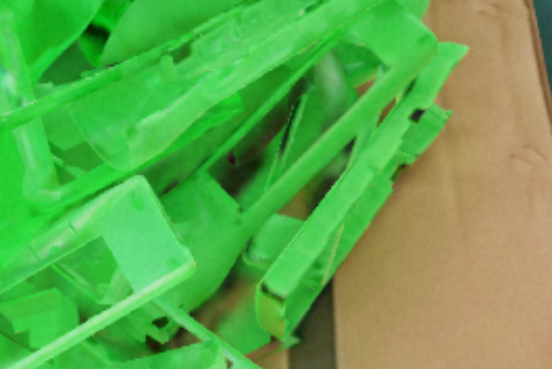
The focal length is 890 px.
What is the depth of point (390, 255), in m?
0.438
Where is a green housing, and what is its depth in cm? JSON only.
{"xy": [276, 303], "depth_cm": 38.6}
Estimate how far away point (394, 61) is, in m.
0.399
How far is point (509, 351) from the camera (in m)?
0.403
